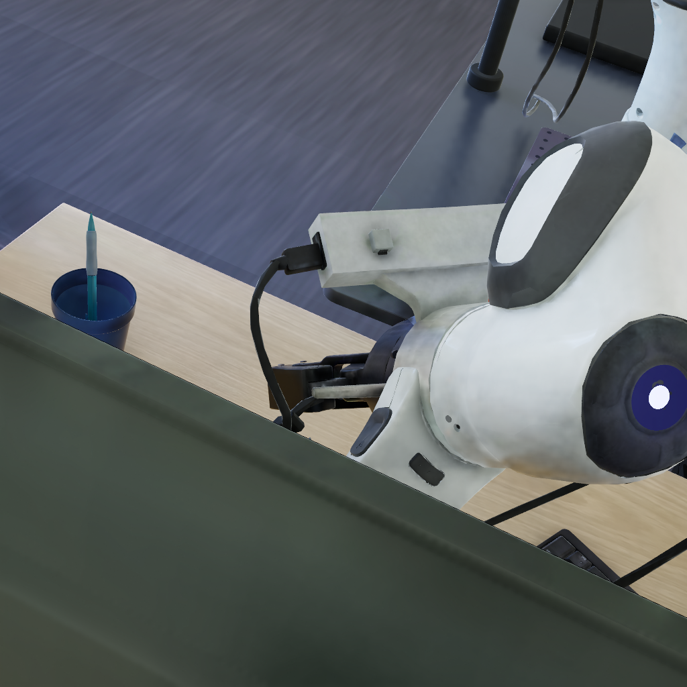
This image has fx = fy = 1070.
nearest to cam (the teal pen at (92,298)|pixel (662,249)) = Pixel (662,249).
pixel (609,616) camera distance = 29.1cm.
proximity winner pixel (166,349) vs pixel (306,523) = Pixel (306,523).
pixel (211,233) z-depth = 251.4cm.
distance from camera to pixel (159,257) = 115.6cm.
